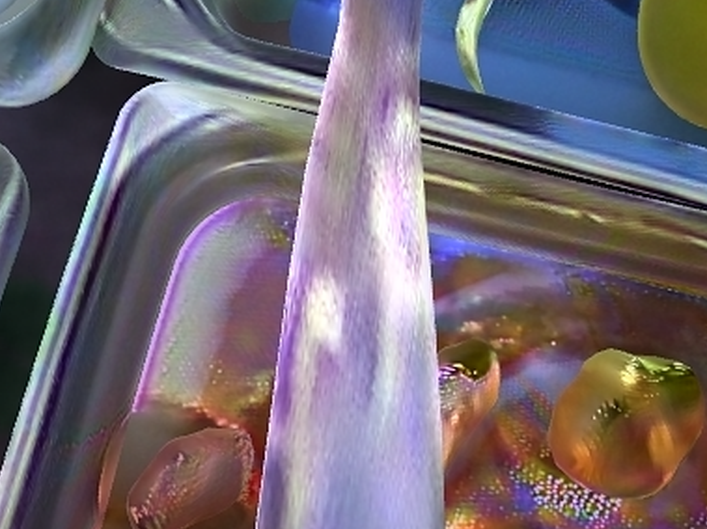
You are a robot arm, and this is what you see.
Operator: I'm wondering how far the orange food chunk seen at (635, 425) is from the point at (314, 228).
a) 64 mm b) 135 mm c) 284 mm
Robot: b
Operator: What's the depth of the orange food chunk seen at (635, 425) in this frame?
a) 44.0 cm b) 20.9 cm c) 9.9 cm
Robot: b
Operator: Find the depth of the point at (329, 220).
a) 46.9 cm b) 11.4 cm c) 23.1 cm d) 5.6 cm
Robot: b
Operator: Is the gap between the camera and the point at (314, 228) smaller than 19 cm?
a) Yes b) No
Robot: a
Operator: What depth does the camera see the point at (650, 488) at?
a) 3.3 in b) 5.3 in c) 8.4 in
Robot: c
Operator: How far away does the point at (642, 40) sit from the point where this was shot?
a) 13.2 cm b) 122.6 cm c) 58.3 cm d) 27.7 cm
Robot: d
